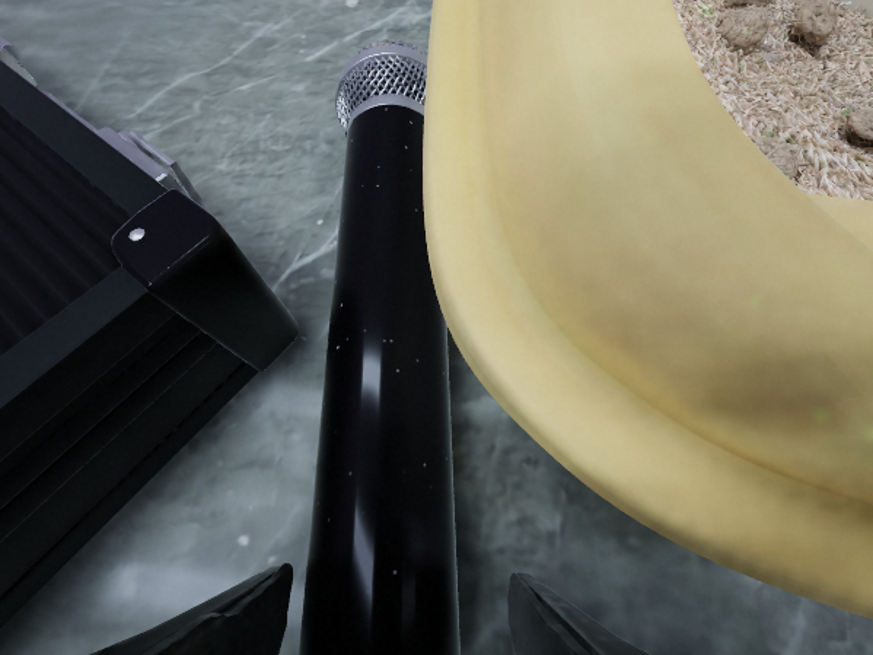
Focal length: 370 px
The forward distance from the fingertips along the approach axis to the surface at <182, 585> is 1.4 cm.
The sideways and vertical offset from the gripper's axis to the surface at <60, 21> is 23.9 cm to the left and 18.6 cm up.
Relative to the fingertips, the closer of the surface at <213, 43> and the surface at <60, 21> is the surface at <213, 43>.
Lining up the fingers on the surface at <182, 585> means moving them 6.7 cm to the left and 2.8 cm down.
